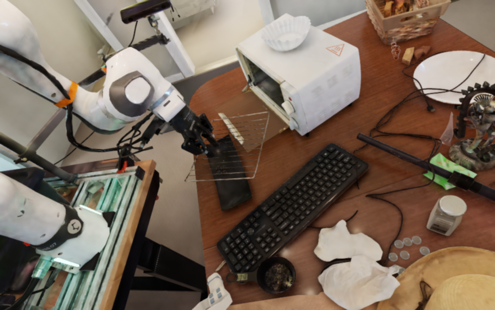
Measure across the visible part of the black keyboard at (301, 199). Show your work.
Actual span ≈ 44.7 cm
Opposite edges: (228, 265), (352, 154)
Span in the image = sqrt((352 - 228)^2 + (265 - 154)^2) = 166 px
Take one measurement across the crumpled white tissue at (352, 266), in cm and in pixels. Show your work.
Actual span ≈ 16.4 cm
Opposite edges: (329, 298), (373, 239)
Span in the image = sqrt((373 - 329)^2 + (298 - 239)^2) = 74 px
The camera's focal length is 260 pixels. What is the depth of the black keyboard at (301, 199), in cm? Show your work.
Distance from the camera = focal length * actual span / span in the image = 260 * 44.7 / 166 = 70.0 cm
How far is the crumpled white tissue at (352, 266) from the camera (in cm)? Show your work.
Distance from the camera = focal length * actual span / span in the image = 260 * 16.4 / 74 = 57.6 cm
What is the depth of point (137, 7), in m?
0.854
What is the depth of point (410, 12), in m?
0.837
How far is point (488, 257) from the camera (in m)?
0.499
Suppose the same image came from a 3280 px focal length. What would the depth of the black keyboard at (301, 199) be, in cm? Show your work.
Distance from the camera = focal length * actual span / span in the image = 3280 * 44.7 / 166 = 883.2 cm
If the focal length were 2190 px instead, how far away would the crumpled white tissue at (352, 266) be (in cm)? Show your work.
Distance from the camera = focal length * actual span / span in the image = 2190 * 16.4 / 74 = 485.4 cm
